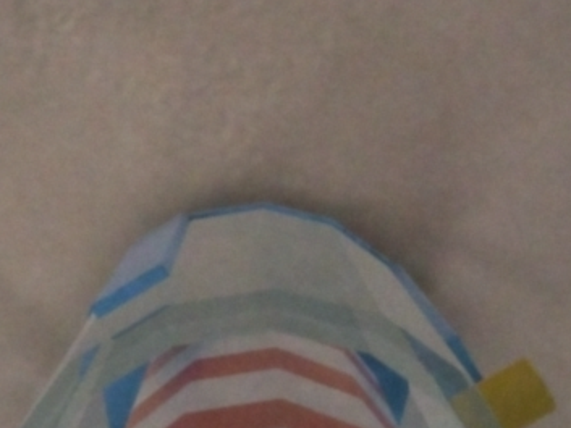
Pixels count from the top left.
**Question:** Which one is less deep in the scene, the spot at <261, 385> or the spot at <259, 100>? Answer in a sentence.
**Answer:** That would be the spot at <261, 385>.

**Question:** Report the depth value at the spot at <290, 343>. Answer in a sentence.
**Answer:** Its depth is about 13.4 centimetres.

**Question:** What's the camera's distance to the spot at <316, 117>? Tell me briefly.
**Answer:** About 18.4 centimetres from the camera.

